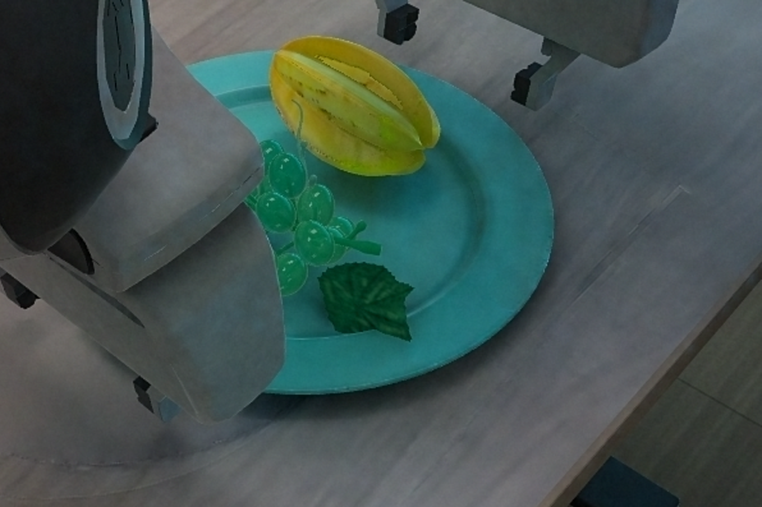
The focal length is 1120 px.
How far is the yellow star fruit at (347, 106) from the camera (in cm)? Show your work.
True size ≈ 9.3 cm
Edges: (269, 67), (432, 148)
Size in pixels = √((432 - 269)² + (148 - 67)²) = 182 px
Depth = focal length × true size / size in pixels = 1120 × 9.3 / 182 = 57.2 cm
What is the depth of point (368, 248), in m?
0.473
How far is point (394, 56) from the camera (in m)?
0.650
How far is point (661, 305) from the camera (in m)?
0.515
